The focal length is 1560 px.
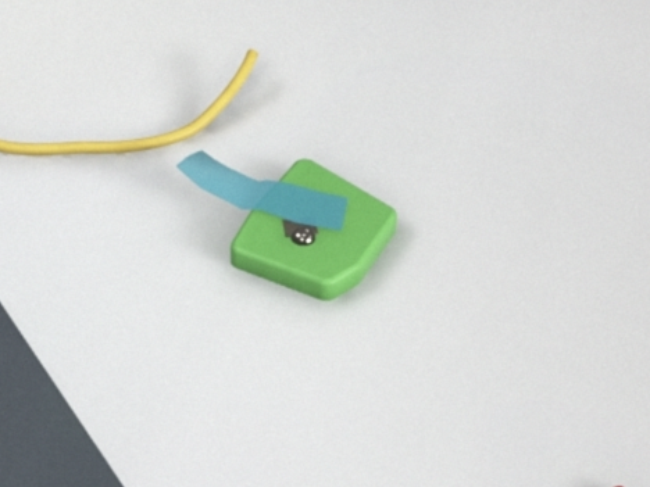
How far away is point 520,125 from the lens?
52.0 centimetres

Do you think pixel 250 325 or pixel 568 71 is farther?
pixel 568 71

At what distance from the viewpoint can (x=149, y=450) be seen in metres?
0.404

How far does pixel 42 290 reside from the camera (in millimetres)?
450

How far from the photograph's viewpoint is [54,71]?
0.536 metres

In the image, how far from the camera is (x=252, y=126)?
0.515 metres

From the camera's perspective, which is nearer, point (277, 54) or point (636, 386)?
point (636, 386)

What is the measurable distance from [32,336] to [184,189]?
0.078 m

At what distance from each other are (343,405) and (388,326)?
0.034 meters

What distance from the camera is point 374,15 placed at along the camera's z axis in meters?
0.570

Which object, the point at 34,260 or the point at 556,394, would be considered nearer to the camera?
the point at 556,394

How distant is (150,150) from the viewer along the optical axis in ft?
1.650

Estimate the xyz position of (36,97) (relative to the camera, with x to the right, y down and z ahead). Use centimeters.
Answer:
(-9.7, -4.9, 52.3)

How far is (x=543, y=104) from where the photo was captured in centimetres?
53.0

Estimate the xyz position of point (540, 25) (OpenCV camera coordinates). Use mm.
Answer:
(78, -79, 569)

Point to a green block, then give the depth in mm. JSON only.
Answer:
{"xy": [335, 236], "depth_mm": 461}

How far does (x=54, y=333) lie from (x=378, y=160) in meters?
0.126

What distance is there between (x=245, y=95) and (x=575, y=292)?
0.139m
